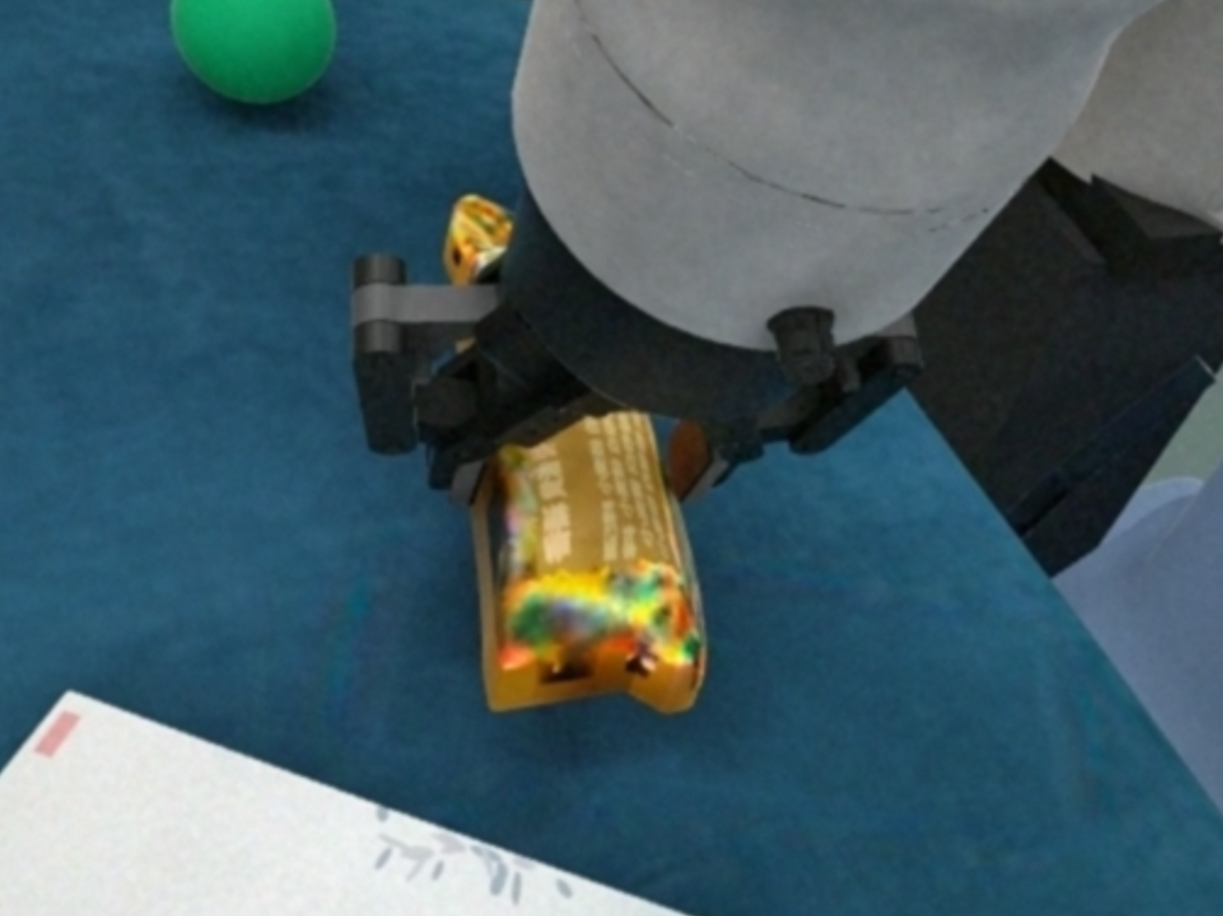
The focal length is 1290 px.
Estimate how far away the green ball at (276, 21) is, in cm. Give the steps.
Real size ≈ 6.3 cm
Edges: (170, 21), (335, 21)
Size in the image = 335 - 170 = 165 px
Depth = focal length × real size / size in the image = 1290 × 6.3 / 165 = 49.3 cm
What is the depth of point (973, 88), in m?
0.167
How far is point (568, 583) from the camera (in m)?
0.331
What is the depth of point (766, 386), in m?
0.256
